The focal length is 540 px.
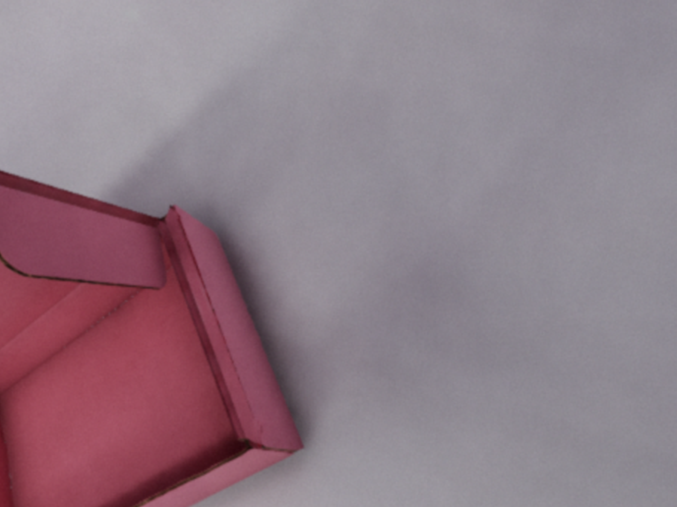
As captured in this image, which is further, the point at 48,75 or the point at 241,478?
the point at 48,75

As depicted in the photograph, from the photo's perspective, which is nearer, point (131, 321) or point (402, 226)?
point (402, 226)

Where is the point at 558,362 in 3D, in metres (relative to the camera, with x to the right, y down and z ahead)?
(0.044, 0.024, 0.138)

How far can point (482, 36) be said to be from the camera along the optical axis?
6.83 inches

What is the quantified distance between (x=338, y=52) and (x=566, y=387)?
4.77 inches

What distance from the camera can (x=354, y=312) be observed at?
158 mm

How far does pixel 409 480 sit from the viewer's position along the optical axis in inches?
5.44

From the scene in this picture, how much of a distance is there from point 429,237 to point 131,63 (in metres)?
0.165

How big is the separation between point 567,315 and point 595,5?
80 millimetres

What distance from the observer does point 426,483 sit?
137 mm

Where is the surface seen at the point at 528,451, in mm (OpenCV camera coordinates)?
(38, 43, 133)

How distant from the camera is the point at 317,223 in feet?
0.566

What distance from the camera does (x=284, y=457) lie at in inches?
5.82

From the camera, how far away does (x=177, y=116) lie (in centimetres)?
21.4

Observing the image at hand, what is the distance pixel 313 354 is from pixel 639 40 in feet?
0.349

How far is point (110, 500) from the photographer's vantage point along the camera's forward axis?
0.535 feet

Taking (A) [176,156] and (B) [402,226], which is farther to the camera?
(A) [176,156]
